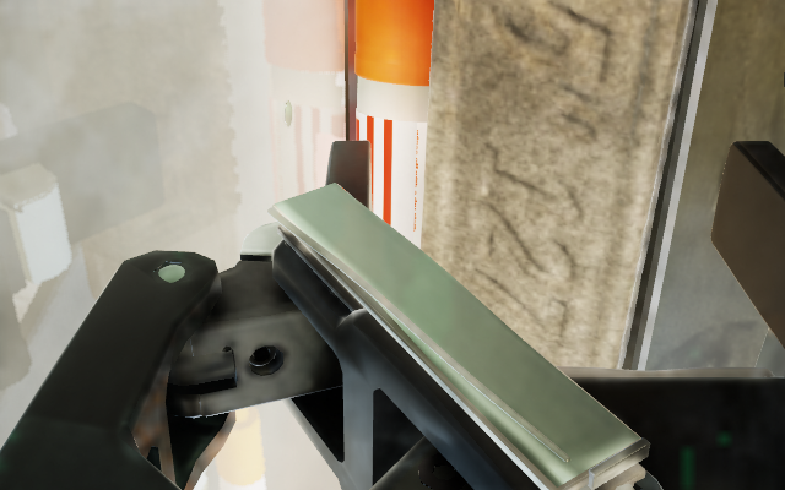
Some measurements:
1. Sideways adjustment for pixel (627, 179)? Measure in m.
Roughly 0.020 m right.
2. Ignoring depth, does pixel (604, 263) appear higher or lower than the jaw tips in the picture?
In the picture, pixel (604, 263) appears lower than the jaw tips.
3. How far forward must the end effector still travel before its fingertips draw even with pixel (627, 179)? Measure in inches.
About 0.3 in, forward only.
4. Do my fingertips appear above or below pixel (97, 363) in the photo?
The fingertips appear above pixel (97, 363) in the photo.
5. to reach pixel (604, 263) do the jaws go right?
yes
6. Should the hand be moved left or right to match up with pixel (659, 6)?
From what I can see, right.
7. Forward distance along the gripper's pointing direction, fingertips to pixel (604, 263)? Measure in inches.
0.3 in or so.
